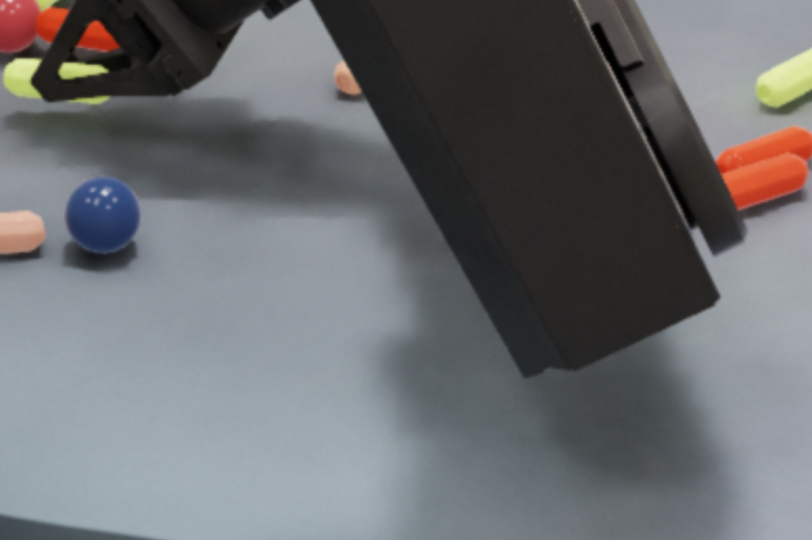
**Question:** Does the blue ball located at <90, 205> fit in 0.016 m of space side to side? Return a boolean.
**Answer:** False

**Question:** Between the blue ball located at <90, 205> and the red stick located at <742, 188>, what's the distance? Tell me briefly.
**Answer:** 0.30 m

